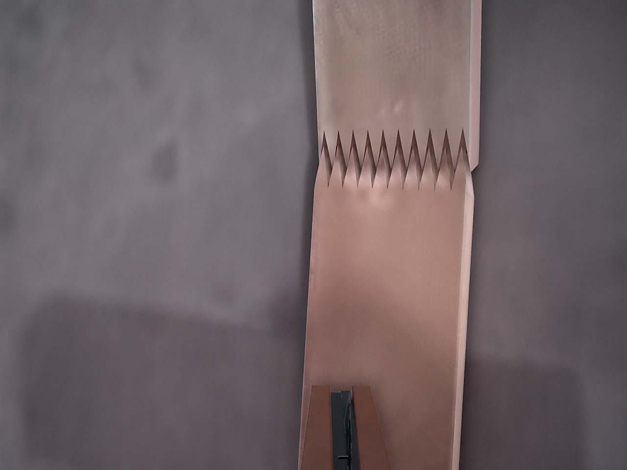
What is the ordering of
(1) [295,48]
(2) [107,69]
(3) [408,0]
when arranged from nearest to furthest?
(3) [408,0] < (1) [295,48] < (2) [107,69]

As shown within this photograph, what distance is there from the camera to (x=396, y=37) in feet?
0.498

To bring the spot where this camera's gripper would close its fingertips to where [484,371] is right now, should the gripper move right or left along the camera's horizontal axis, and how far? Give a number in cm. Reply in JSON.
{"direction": "right", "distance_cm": 3.8}

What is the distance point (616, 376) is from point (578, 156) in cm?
5.5

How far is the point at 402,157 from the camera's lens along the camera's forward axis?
16.2 cm

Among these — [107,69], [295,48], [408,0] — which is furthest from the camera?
[107,69]

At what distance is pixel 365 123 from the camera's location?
0.523ft

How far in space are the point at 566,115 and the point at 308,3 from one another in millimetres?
80

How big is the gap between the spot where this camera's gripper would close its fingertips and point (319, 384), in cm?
1.7

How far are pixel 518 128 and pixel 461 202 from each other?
29mm

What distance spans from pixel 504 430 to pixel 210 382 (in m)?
0.086

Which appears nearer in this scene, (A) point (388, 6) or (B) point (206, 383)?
(A) point (388, 6)

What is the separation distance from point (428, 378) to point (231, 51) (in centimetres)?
11.3

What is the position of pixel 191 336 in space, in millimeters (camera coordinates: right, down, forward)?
(-38, 31, 195)

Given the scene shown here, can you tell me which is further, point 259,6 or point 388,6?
point 259,6

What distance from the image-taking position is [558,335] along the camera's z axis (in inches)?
6.26

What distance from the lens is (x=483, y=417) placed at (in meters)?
0.165

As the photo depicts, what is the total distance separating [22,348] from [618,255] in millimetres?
189

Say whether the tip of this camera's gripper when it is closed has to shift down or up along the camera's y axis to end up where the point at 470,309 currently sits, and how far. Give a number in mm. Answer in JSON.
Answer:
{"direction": "up", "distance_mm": 28}

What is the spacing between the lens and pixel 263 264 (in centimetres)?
18.7

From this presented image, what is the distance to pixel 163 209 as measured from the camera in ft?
0.655

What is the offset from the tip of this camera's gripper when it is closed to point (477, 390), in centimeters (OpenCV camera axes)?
(3.7, -0.6, 1.6)

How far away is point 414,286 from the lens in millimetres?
155

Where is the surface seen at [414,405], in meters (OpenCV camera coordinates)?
(0.025, 0.042, 0.155)

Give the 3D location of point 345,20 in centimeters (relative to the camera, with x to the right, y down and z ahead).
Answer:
(0.8, -5.3, 15.5)

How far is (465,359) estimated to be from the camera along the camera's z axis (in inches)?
6.56
